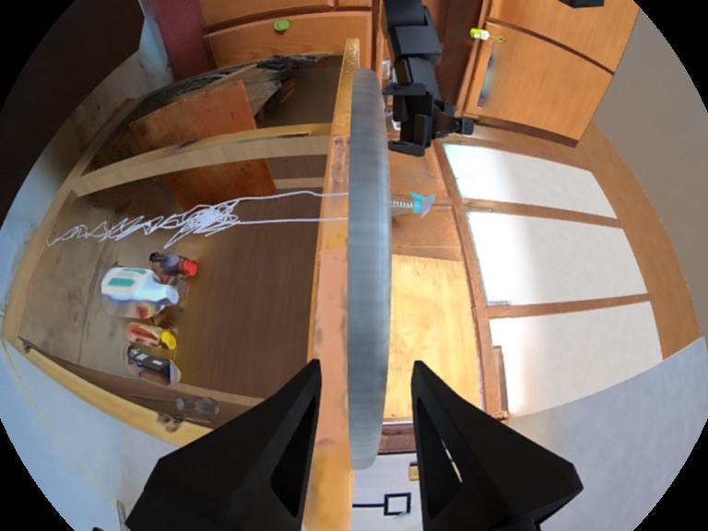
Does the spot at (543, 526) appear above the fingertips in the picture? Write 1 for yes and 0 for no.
0
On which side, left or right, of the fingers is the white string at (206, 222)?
Left
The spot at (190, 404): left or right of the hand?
Left
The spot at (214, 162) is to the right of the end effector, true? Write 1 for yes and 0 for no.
0
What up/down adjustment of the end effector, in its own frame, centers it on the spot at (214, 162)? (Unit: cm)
Up 9.4 centimeters
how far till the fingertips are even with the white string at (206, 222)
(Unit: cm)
~10.6 centimeters
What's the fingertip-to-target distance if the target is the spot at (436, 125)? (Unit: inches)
~16.6 inches
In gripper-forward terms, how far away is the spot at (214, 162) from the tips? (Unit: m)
~0.262 meters
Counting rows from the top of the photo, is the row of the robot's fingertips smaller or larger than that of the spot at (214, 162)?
Larger
